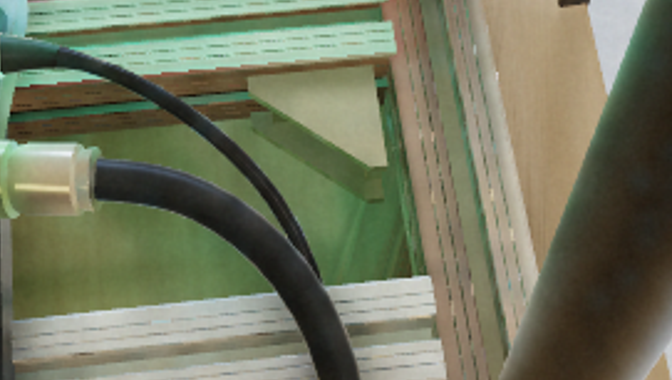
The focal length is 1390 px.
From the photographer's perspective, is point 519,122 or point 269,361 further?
point 519,122

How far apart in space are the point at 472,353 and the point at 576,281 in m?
0.22

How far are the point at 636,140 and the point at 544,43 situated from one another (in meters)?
0.37

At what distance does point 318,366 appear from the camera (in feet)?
1.45

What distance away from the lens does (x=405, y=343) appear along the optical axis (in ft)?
1.51

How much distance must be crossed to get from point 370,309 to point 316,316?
0.03 metres

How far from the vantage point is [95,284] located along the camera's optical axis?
50.8 cm

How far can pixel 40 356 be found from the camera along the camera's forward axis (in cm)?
45.6

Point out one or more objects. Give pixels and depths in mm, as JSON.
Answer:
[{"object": "thick cord", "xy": [179, 190], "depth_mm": 437}, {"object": "thin cord", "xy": [221, 140], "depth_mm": 463}]

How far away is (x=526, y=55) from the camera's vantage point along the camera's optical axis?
0.55m

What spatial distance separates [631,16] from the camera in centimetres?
141.4

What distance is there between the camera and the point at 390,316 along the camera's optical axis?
1.522 feet

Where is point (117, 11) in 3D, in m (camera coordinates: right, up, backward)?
(-0.080, 0.065, -0.513)

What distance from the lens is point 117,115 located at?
523 millimetres

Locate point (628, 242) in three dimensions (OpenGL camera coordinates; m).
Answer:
(0.046, -0.008, -0.216)

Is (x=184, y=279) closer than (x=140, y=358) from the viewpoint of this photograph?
No

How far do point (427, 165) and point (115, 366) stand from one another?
0.13 metres

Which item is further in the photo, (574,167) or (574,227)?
(574,167)
